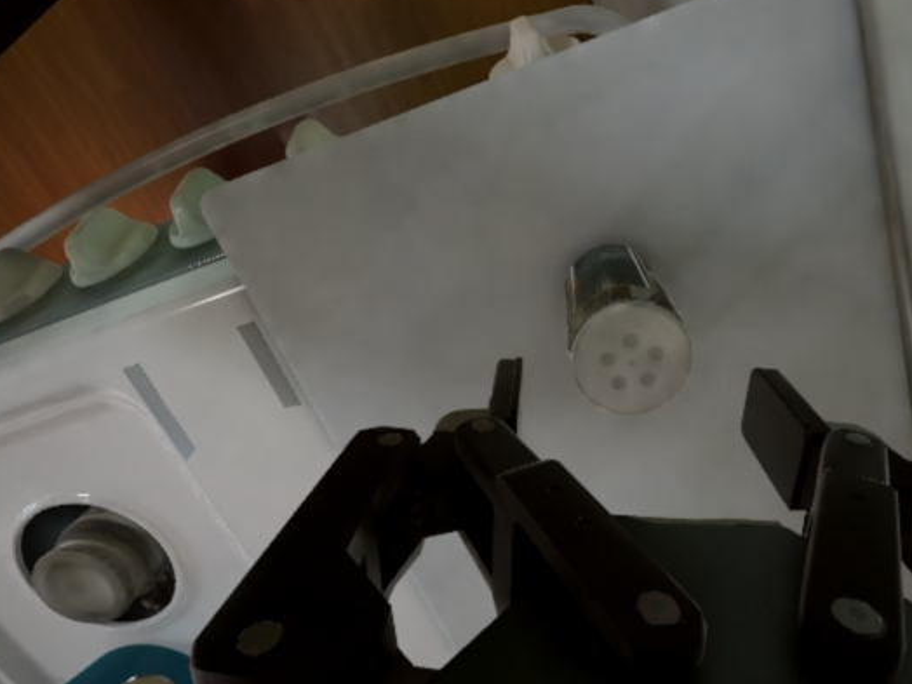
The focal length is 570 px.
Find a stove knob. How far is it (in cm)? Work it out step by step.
Location: (119, 246)
Opposite edges: (71, 277), (130, 218)
Size in pixels = sqrt((130 - 71)^2 + (277 - 218)^2) = 83 px
Physical size ≈ 4.8 cm
Distance = focal length * physical size / size in pixels = 570 * 4.8 / 83 = 33.0 cm
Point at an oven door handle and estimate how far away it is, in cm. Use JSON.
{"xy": [394, 67], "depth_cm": 37.6}
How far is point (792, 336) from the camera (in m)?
0.277
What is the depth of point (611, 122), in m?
0.242
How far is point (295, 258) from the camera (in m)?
0.268
